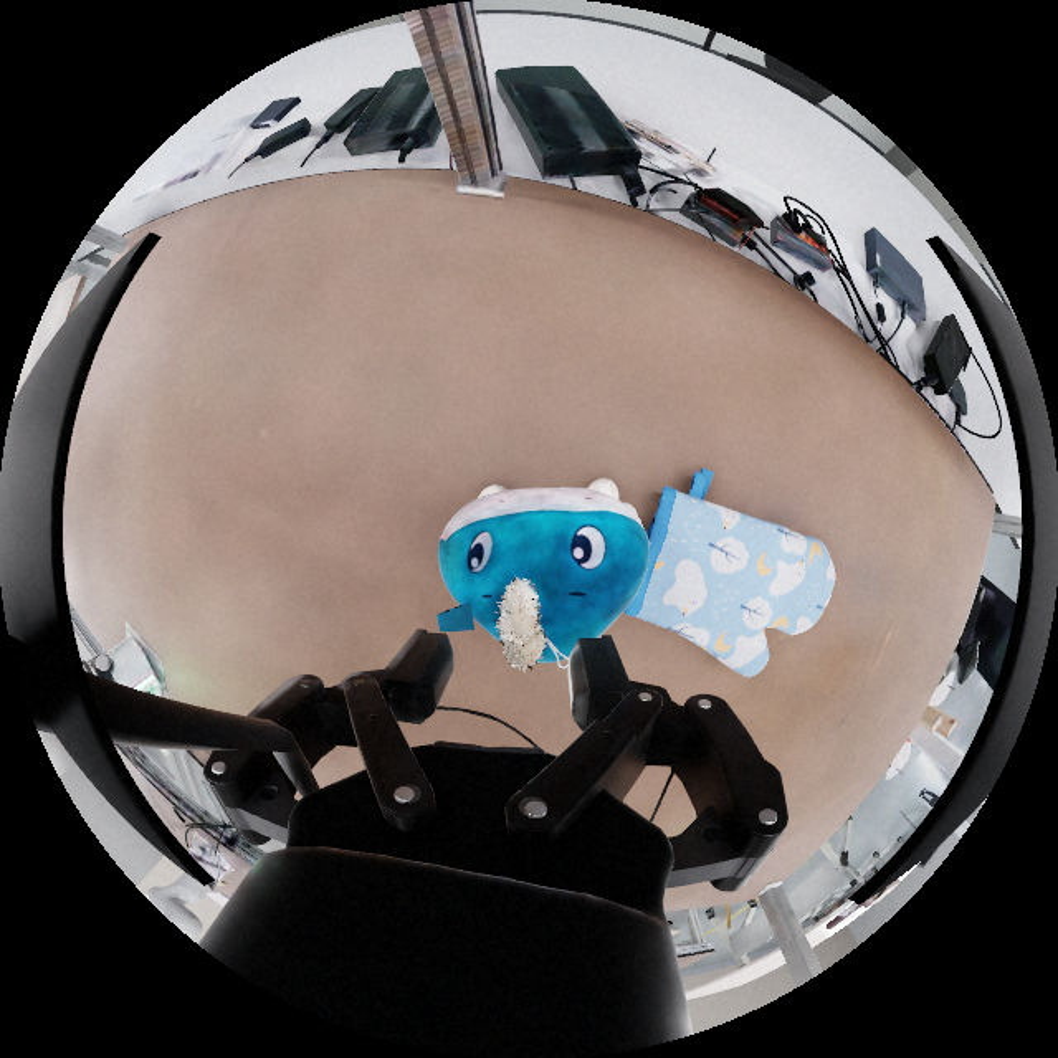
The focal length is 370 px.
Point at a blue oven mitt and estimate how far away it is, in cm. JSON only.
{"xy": [771, 569], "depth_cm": 33.3}
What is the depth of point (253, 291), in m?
0.340
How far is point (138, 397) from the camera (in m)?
0.365
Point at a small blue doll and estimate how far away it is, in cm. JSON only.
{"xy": [505, 557], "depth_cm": 19.9}
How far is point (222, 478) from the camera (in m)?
0.378
